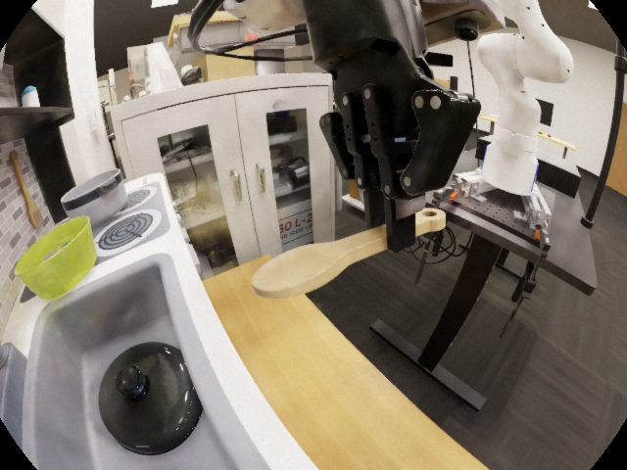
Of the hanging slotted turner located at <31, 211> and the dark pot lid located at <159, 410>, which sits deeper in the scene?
hanging slotted turner
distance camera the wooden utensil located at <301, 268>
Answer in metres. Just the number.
0.143
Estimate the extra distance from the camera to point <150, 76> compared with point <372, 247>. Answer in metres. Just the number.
0.445
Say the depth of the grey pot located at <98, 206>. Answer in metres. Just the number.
0.282
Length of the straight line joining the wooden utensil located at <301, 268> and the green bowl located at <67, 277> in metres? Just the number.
0.241
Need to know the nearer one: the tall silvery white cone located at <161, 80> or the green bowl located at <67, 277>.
green bowl
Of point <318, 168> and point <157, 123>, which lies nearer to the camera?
point <157, 123>
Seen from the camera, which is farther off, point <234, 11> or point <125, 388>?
point <125, 388>
